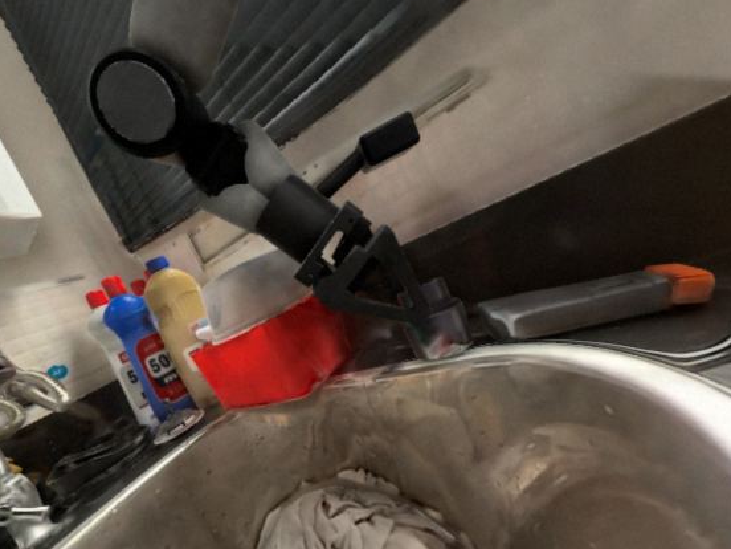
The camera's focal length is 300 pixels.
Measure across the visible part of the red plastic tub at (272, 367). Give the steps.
Real span ≈ 18.0 cm
Opposite edges: (214, 391), (344, 328)
Span in pixels = √((344 - 214)² + (391 - 328)²) = 144 px
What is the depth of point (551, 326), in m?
0.210
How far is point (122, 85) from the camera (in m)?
0.186
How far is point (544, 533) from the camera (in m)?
0.194
